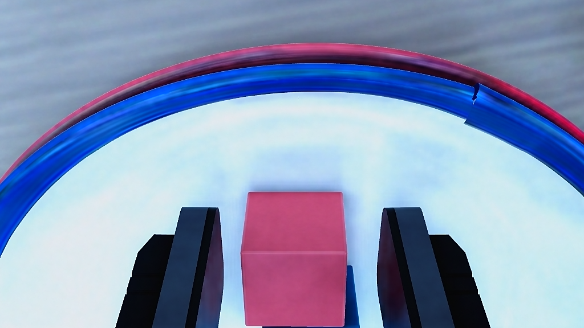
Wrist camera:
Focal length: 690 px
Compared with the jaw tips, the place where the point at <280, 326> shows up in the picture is lower.
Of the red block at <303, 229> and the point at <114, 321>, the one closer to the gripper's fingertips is the red block at <303, 229>.
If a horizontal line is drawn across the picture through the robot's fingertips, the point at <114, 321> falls below it.
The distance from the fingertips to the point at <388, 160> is 2.9 cm.
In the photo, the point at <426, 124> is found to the right of the gripper.
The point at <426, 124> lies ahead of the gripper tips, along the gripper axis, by 0.6 cm.
